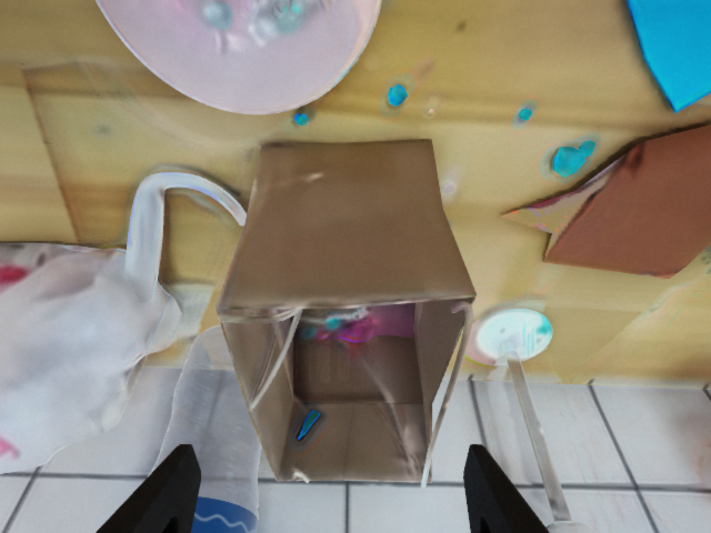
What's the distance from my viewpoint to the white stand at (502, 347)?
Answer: 301 mm
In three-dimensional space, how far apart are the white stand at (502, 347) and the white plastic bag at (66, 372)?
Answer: 264 mm
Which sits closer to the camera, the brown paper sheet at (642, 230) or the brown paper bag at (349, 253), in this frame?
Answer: the brown paper bag
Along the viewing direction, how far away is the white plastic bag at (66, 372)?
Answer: 209 mm
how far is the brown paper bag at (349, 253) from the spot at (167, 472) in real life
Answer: 84 mm
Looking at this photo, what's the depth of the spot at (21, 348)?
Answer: 200 mm
